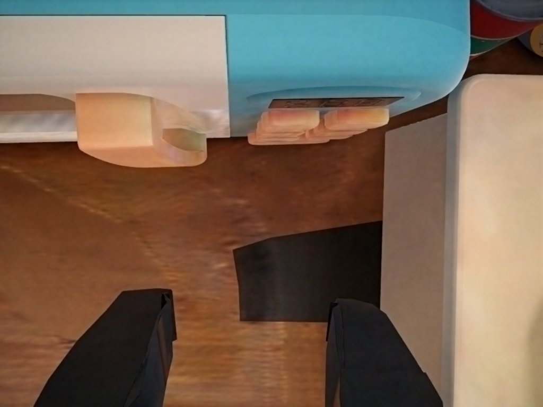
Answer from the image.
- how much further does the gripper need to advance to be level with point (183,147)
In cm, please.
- About 9.4 centimetres.
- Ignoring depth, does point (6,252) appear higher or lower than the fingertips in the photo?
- Point (6,252) is higher in the photo.
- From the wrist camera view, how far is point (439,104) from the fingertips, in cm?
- My estimate: 17.2 centimetres.
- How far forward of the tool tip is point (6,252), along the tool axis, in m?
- Around 0.094 metres to go.
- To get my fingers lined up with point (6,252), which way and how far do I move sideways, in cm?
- Should be 12.5 centimetres to the left.
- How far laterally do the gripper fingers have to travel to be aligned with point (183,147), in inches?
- About 1.2 inches to the left, I think.
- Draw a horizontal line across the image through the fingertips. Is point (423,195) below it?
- No.
